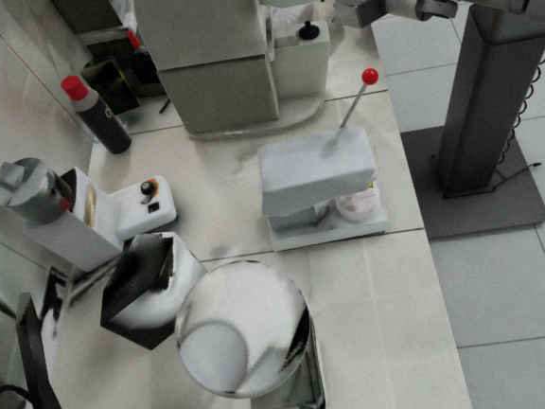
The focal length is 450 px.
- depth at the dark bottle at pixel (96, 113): 0.83 m
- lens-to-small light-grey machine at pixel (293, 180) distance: 0.58 m
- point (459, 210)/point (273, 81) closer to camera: point (273, 81)
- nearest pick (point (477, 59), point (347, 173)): point (347, 173)
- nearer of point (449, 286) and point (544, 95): point (449, 286)
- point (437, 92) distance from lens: 1.95 m
